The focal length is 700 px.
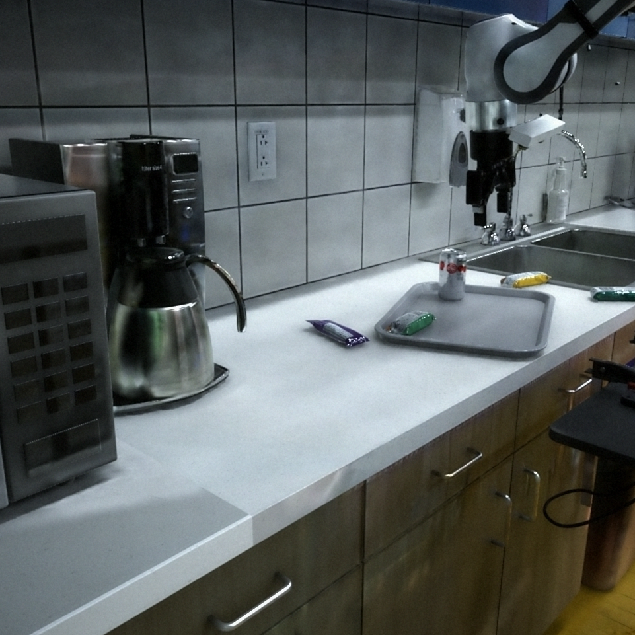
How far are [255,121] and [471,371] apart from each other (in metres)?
0.688

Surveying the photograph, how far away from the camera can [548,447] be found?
1382 millimetres

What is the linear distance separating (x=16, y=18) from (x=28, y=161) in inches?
9.88

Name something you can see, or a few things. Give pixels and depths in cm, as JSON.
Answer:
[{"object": "gray tray", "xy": [517, 334], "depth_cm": 128.6}, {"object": "steel coffee carafe", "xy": [162, 359], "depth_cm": 95.6}]

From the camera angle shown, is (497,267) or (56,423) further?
(497,267)

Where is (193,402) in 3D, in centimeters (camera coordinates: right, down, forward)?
(-17.9, 12.2, 100.5)

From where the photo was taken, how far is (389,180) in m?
1.797

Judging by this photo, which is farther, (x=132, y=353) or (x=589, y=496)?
(x=589, y=496)

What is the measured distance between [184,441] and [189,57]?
0.755 metres

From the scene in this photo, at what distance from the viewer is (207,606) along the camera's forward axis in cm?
75.0

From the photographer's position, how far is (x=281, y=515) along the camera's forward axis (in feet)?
2.506

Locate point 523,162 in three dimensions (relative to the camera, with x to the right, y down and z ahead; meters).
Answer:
(0.679, -0.509, 2.300)

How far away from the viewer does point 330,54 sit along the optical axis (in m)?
1.549

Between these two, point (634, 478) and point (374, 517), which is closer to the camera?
point (374, 517)

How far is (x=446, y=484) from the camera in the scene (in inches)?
43.12

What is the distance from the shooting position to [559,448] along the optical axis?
4.681 feet

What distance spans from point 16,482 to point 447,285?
3.280ft

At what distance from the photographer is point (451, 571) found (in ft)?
3.852
